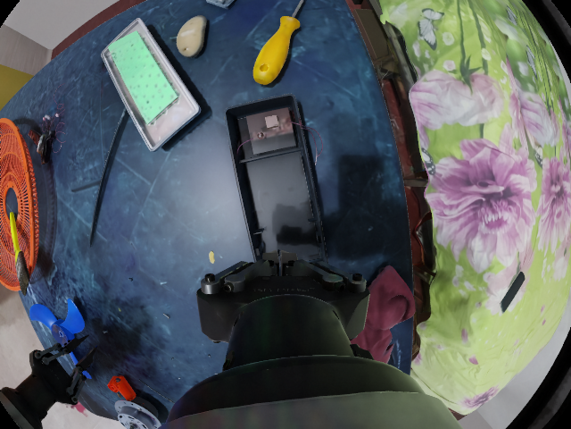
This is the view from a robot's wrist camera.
The distance from the camera to the flat black slab @ (508, 299) is 486 millimetres.
The image puts the black plastic box @ (261, 156) at a depth of 241 millimetres.
The yellow handled screwdriver @ (271, 58) lies at roughly 213 millimetres from the camera.
The spot at (438, 322) is farther from the camera than the grey fan motor @ (139, 415) by 481 millimetres.
